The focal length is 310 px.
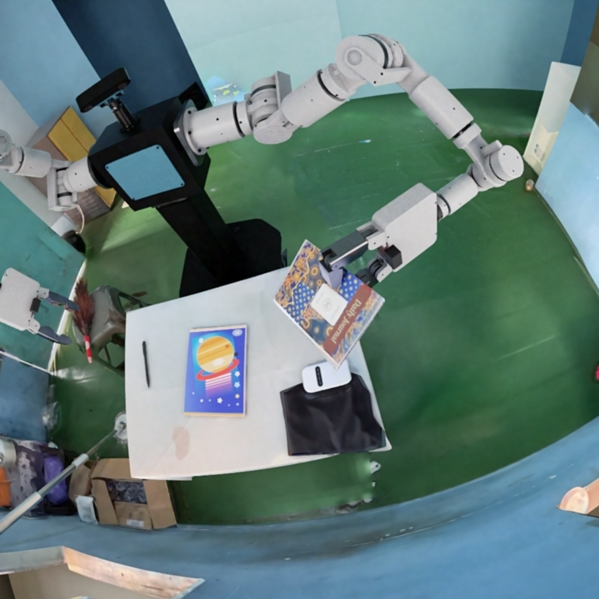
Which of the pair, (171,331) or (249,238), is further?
(249,238)

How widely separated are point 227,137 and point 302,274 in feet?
1.50

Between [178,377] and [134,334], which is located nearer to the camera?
[178,377]

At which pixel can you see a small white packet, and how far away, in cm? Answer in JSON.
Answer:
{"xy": [83, 506], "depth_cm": 105.8}

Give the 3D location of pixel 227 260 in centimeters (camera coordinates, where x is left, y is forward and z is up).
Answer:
(30.9, 129.9, 16.6)

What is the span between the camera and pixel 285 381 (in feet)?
2.28

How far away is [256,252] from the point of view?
1.46m

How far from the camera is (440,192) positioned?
0.55m

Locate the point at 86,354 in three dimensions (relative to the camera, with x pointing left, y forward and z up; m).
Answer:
(0.992, 1.195, -0.257)

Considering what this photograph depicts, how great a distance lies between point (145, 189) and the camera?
0.86 meters

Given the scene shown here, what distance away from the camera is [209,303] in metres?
0.82

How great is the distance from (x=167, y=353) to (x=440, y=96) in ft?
2.90

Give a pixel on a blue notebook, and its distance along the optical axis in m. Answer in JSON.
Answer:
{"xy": [213, 378], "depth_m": 0.723}

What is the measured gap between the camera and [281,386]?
691 mm

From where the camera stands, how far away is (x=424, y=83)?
0.46 meters

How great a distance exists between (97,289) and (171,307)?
0.76m

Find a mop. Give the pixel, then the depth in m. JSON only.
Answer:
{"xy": [123, 429], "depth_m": 1.379}

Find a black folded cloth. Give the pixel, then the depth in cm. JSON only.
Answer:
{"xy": [315, 422], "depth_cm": 63.6}

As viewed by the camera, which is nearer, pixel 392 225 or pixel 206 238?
pixel 392 225

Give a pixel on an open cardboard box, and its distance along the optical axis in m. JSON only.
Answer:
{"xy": [141, 516], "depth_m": 1.050}

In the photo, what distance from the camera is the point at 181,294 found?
4.741 ft

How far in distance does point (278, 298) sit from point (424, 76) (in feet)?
1.83
